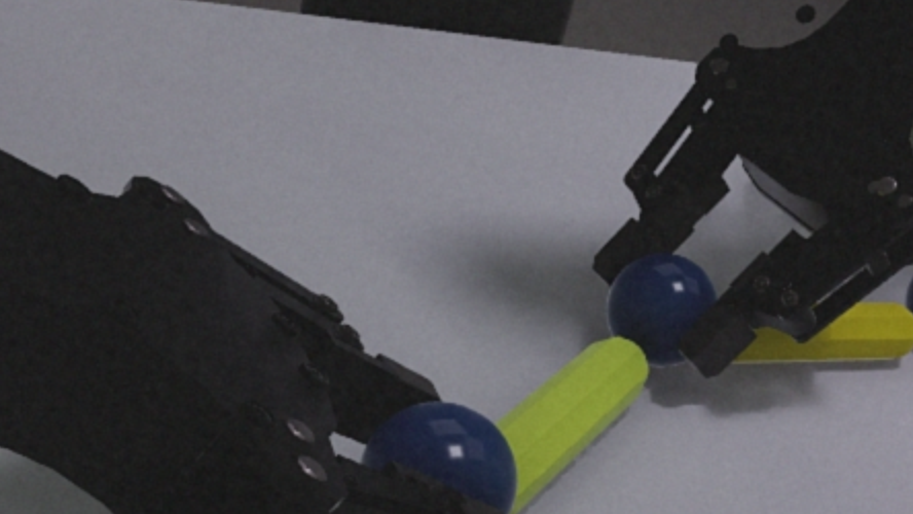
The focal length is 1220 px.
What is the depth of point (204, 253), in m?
0.22
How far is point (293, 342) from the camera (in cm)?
22.2
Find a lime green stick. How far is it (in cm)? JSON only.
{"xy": [568, 412], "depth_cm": 31.2}
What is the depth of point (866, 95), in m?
0.35
